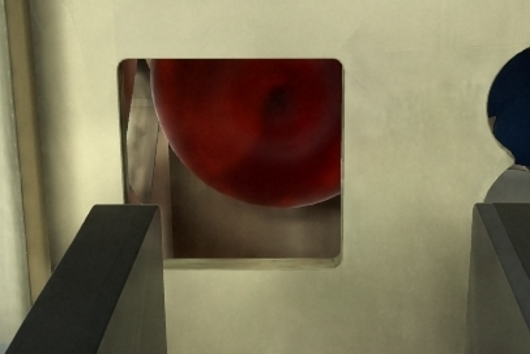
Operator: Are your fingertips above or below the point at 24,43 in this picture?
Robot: Below.
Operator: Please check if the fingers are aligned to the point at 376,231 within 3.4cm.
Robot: Yes.
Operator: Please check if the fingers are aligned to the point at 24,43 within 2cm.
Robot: No.
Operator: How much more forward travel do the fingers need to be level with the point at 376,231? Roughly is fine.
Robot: Roughly 4cm.
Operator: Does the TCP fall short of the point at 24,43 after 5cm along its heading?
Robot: No.
